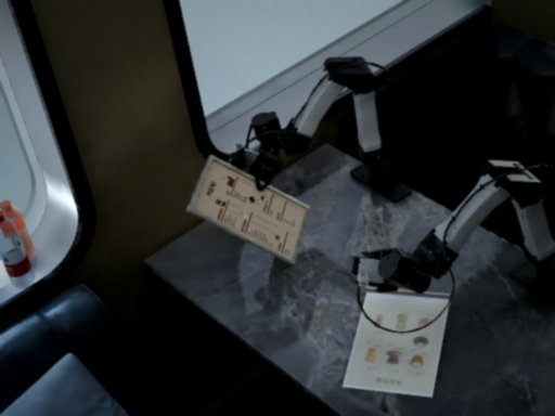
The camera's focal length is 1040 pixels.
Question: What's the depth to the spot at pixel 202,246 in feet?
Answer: Roughly 9.5 ft from the viewpoint.

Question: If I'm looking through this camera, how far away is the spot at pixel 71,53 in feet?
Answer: That's 8.0 ft.

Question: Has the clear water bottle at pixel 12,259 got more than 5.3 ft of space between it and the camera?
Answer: yes

